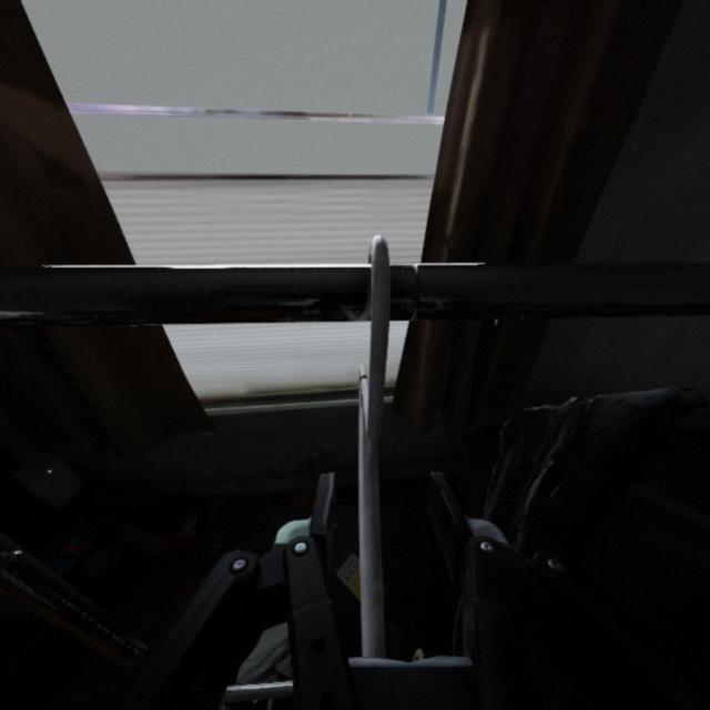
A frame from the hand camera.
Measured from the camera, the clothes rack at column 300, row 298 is 0.110 m away.
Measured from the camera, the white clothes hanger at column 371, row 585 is 0.127 m away.
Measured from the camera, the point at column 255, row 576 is 0.085 m away.
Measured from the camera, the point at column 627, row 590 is 0.374 m away.
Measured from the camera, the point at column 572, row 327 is 1.342 m away.
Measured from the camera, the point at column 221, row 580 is 0.082 m away.
